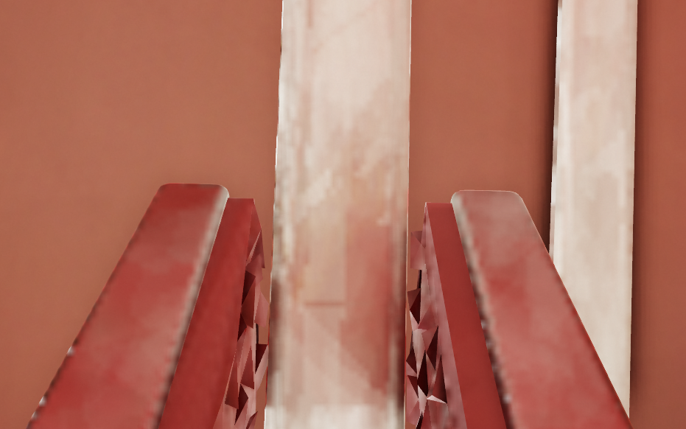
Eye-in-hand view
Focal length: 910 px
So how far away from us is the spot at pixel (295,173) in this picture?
7.6 cm

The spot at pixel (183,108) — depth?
14.6 cm

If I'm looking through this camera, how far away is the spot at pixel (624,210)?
13.7 cm

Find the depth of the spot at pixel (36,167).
14.5 cm

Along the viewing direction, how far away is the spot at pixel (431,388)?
5.3 cm

